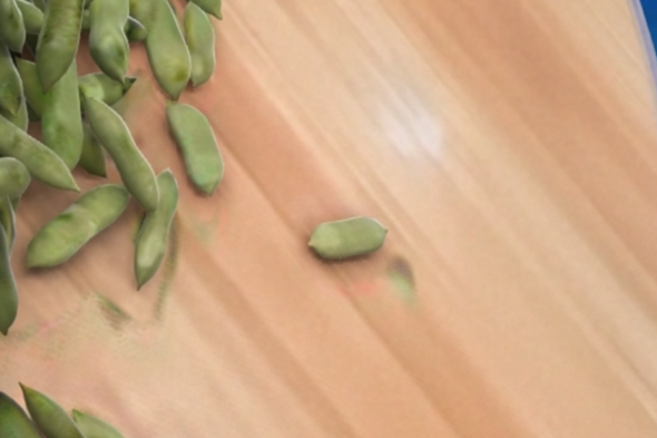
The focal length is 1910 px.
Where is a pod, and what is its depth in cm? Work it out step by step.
Location: (194, 137)
Edges: (180, 102), (214, 188)
Span in the image = sqrt((214 - 180)^2 + (188 - 102)^2) = 92 px
Actual span ≈ 3.1 cm
Depth = focal length * actual span / span in the image = 1910 * 3.1 / 92 = 64.4 cm
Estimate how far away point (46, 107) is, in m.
0.571
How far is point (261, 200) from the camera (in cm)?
62.0
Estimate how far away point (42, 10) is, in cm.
59.2
